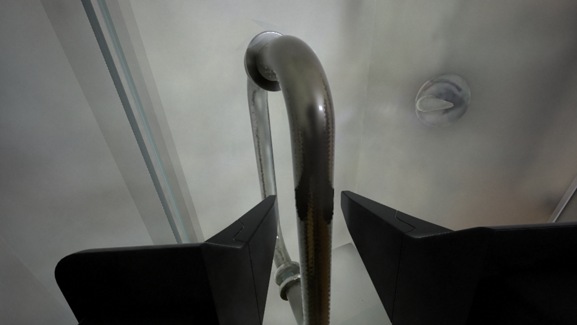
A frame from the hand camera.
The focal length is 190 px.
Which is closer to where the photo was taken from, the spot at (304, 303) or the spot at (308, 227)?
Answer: spot at (308, 227)
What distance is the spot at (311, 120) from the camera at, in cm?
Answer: 6.8
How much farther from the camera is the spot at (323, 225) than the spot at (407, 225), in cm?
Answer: 2.7
